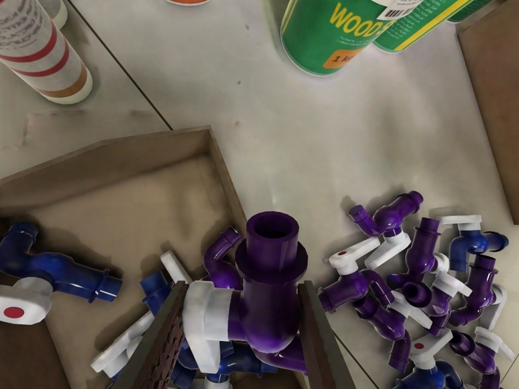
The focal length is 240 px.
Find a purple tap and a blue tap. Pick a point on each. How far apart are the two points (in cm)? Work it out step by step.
Purple tap: pixel (205, 325), depth ≈ 10.0 cm
Blue tap: pixel (468, 242), depth ≈ 29.4 cm
Difference across the image ≈ 28.0 cm
Depth difference = 29.4 − 10.0 = 19.4 cm
Straight-line distance = √(difference across the image² + depth difference²) = √(28.0² + 19.4²) = 34.1 cm
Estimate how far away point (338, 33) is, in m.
0.211
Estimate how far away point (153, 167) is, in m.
0.222
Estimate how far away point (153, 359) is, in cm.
7.3
